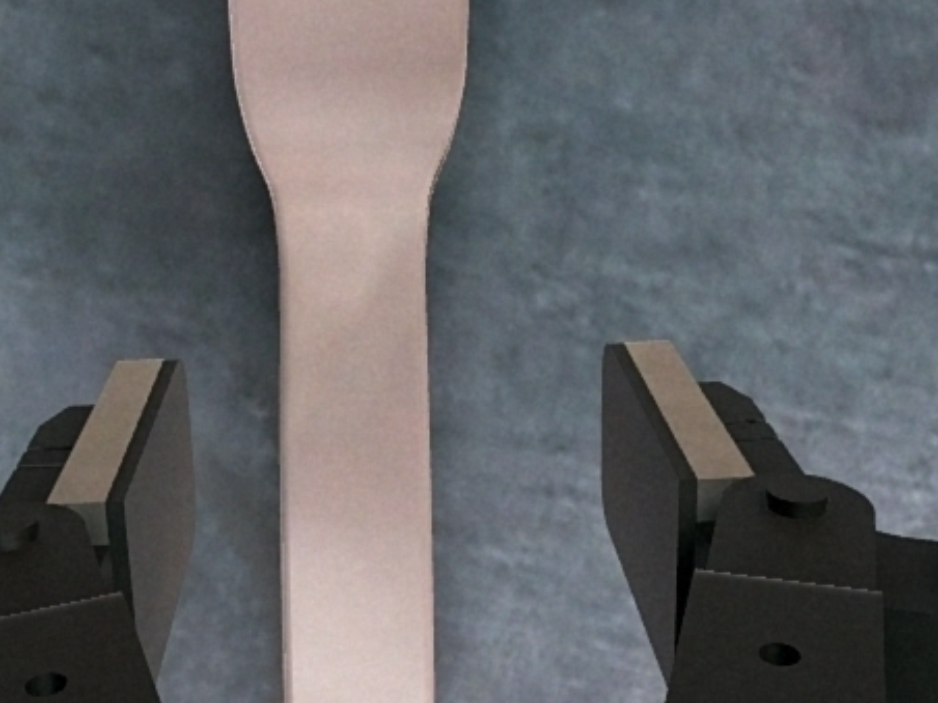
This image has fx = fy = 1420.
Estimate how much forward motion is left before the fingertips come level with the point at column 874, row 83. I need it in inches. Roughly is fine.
about 4 inches

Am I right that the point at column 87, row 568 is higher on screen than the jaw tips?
no

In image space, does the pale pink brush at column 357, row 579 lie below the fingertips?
yes

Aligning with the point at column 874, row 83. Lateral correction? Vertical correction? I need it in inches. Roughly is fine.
right: 3 inches and up: 1 inch

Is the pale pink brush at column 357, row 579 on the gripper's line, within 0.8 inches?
no

